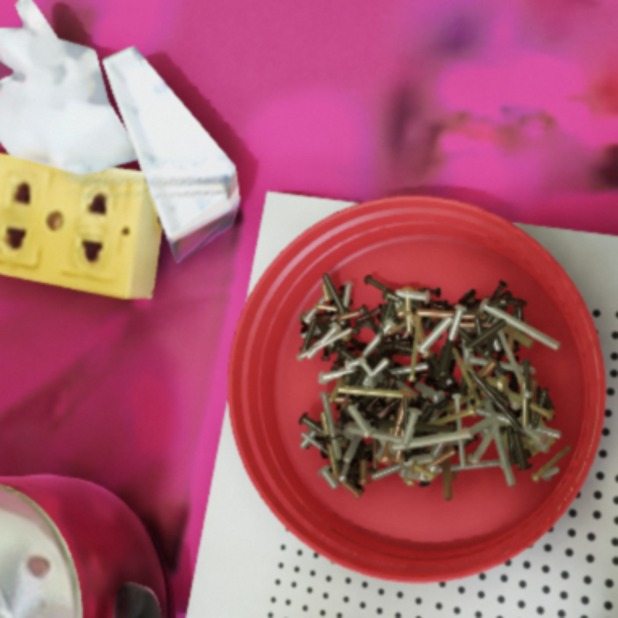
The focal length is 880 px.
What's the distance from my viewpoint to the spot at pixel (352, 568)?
about 30.0 cm
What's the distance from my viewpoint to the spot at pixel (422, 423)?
about 30.3 cm
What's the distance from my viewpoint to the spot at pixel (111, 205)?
about 38.7 cm
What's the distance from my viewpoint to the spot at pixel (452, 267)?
about 33.3 cm
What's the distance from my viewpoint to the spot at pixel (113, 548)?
about 34.7 cm
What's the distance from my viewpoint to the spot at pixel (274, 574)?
about 33.9 cm
